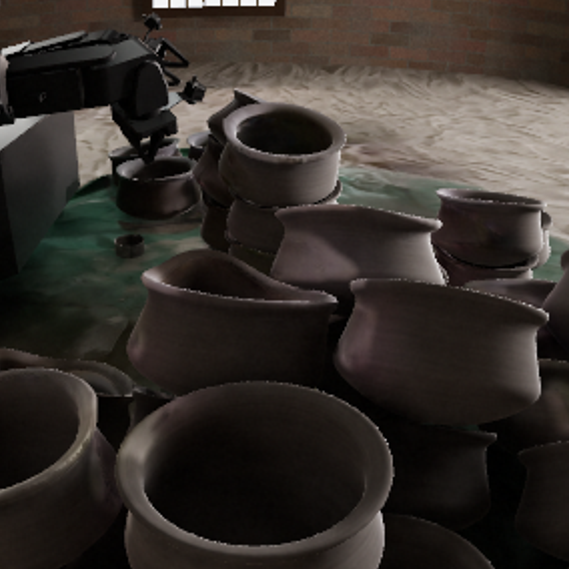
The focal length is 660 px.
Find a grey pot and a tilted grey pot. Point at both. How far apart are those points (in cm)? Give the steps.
Grey pot: at (249, 489), depth ≈ 50.6 cm
Tilted grey pot: at (13, 433), depth ≈ 53.4 cm
Gap across the image ≈ 21.6 cm
Depth gap = 53.4 - 50.6 = 2.8 cm
Distance = √(gap across the image² + depth gap²) = √(21.6² + 2.8²) = 21.8 cm
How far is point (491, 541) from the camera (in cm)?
62.2
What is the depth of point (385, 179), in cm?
168.5
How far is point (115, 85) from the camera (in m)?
0.83
